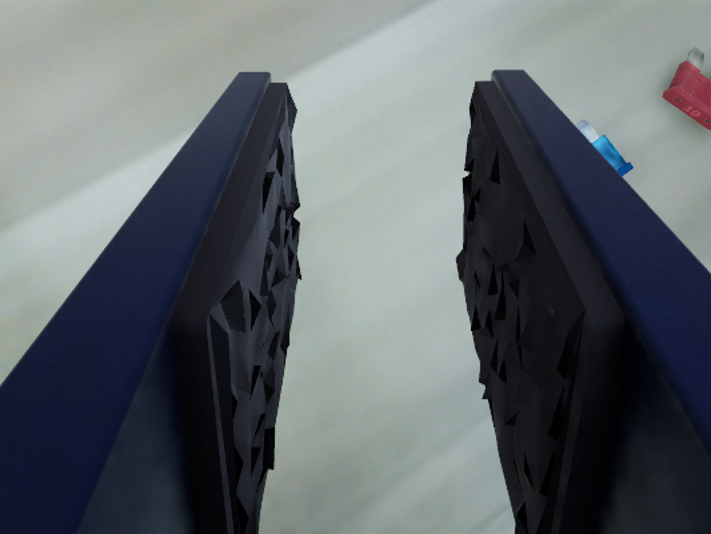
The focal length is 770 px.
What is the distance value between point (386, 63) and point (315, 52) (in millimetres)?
19

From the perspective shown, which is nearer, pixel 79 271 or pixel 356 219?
pixel 79 271

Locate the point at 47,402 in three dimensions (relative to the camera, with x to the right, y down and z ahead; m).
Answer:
(-0.014, 0.006, 0.035)

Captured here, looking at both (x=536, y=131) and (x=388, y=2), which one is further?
(x=388, y=2)

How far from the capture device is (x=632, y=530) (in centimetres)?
4.1

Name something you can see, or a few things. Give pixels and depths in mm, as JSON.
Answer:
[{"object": "red fuse", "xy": [699, 98], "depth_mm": 224}]

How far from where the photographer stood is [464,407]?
204 millimetres

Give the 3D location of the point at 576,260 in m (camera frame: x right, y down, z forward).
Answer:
(0.014, 0.000, 0.048)

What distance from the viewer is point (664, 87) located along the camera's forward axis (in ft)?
0.738

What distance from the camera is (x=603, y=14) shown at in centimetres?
21.9

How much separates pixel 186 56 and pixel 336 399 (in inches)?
3.58

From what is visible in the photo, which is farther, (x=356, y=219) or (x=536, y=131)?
(x=356, y=219)

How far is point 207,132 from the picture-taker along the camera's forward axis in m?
0.068

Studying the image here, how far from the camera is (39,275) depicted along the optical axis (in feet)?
0.569

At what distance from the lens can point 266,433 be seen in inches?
2.61

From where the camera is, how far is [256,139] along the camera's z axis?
0.225ft
